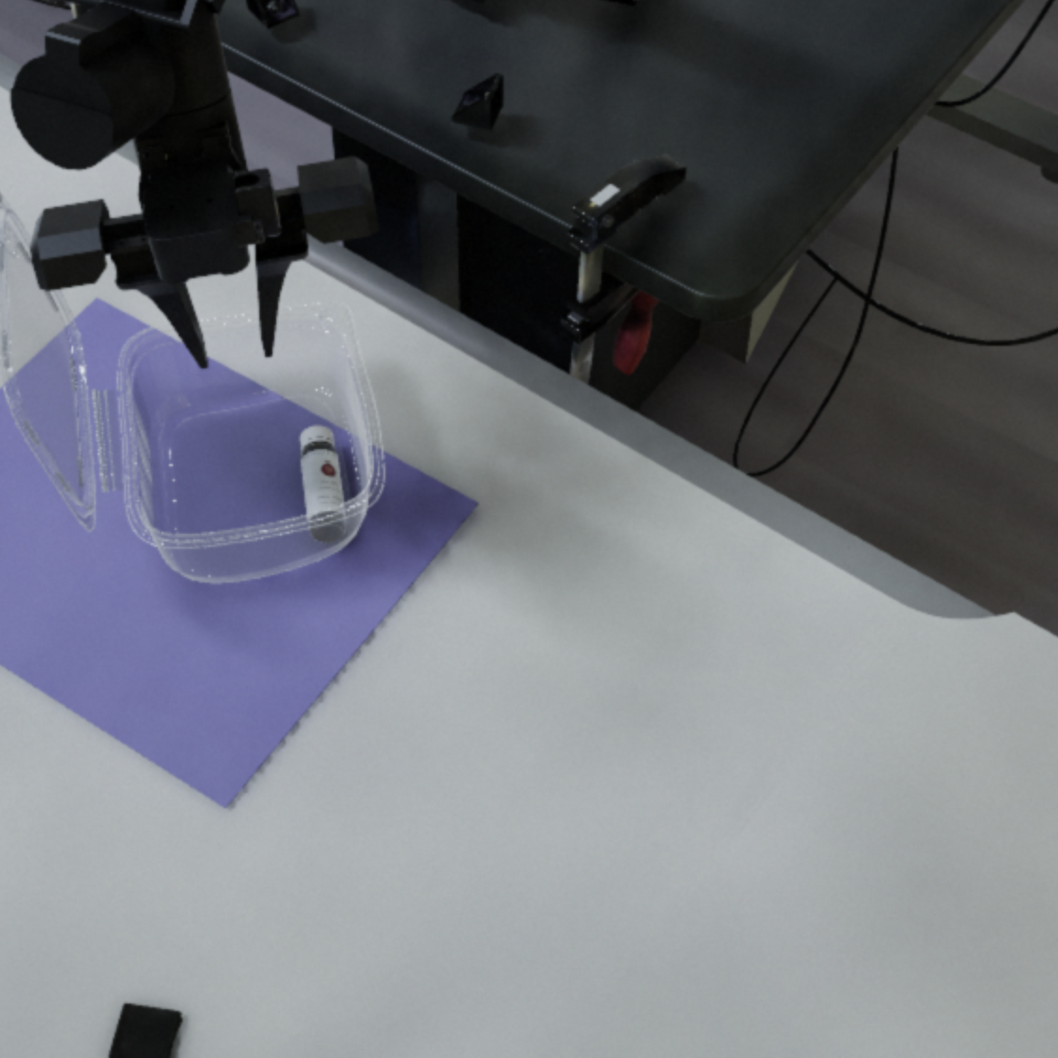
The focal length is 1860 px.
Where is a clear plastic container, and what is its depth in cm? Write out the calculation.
Location: (230, 510)
Edges: (99, 466), (379, 427)
Size in the image = √((379 − 99)² + (466 − 427)²) = 283 px
True size ≈ 17.3 cm
Distance from the camera = focal length × true size ÷ size in the image = 1860 × 17.3 ÷ 283 = 113.7 cm
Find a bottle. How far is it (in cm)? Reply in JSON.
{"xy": [322, 472], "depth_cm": 118.0}
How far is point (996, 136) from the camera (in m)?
2.38
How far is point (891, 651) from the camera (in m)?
1.13
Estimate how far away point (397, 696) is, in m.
1.12
